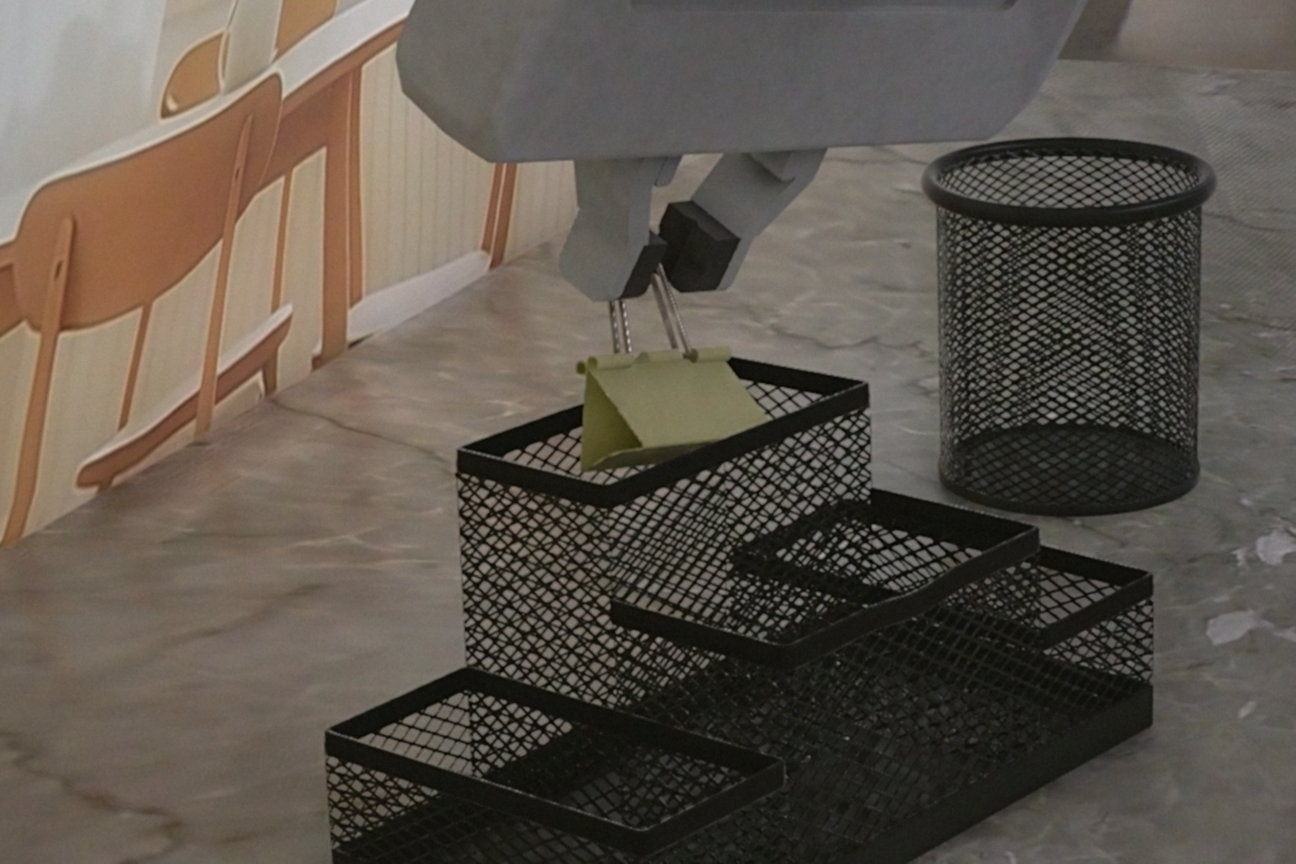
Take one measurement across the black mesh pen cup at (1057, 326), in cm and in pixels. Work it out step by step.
Physical size ≈ 7.9 cm
Opposite edges: (937, 326), (1199, 326)
Size in the image = 1199 - 937 = 262 px
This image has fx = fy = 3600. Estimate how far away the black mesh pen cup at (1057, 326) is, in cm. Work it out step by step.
Distance from the camera = focal length × physical size / size in the image = 3600 × 7.9 / 262 = 108.5 cm
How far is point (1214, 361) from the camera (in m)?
1.238
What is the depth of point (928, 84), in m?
0.875
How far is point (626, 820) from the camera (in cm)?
85.8
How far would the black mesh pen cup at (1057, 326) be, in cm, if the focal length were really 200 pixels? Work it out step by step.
Distance from the camera = focal length × physical size / size in the image = 200 × 7.9 / 262 = 6.0 cm
